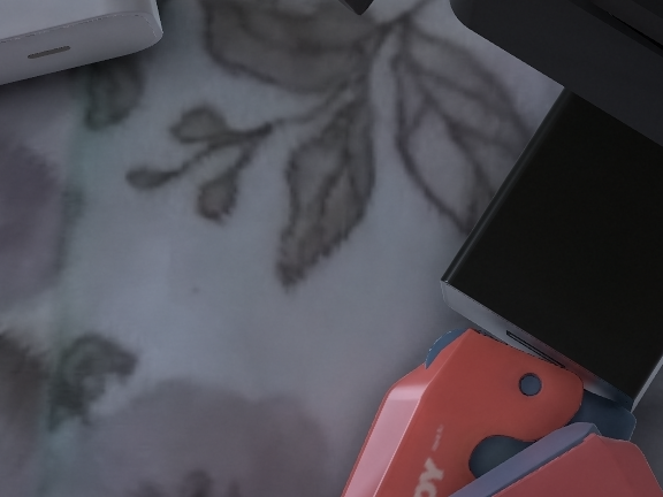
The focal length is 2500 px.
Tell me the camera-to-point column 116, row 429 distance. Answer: 47.5 centimetres
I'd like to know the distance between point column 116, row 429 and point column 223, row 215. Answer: 4.6 centimetres
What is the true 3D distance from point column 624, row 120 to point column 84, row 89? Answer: 18.5 centimetres
